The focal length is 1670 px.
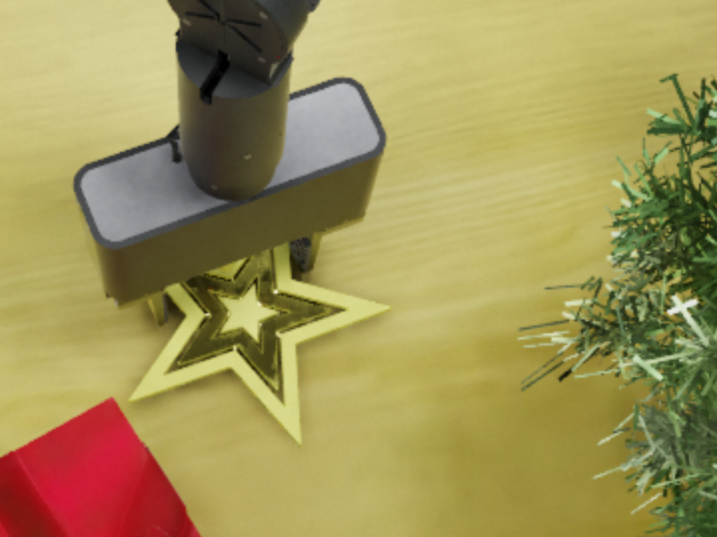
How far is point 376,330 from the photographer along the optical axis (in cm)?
91.9

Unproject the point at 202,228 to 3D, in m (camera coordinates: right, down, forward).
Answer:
(-0.073, -0.019, 0.784)

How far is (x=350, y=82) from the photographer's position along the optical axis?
806mm

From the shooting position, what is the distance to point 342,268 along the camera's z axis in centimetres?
93.4

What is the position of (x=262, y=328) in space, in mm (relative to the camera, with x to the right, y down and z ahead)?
(-52, 33, 909)

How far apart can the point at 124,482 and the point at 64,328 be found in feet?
0.538

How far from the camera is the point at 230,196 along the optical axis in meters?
0.773

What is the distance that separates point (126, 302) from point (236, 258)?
0.059 meters

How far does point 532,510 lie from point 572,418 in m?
0.057

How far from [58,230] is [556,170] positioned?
286mm

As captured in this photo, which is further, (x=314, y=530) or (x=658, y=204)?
(x=314, y=530)

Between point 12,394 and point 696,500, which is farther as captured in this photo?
point 12,394

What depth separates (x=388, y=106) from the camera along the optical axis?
980mm

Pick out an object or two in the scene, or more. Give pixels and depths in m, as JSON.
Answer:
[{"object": "gold star ornament", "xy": [246, 308], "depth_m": 0.912}]

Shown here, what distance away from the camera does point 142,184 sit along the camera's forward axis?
0.777 m

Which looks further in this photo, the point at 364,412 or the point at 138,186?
the point at 364,412

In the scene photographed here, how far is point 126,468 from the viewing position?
77.1 cm

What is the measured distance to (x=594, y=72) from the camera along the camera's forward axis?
99.9 cm
